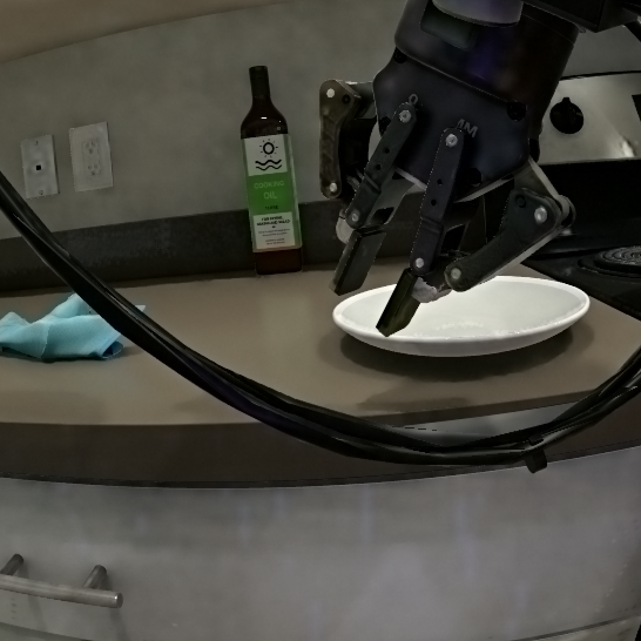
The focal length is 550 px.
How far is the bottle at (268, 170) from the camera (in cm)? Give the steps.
True size ≈ 30.2 cm
Opposite edges: (258, 78), (280, 273)
Apparent size = sqrt((280 - 258)^2 + (273 - 78)^2) = 196 px
Depth = focal length * true size / apparent size = 550 * 30.2 / 196 = 84.7 cm
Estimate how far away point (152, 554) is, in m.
0.340
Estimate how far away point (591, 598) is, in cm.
29.6
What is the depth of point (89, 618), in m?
0.361
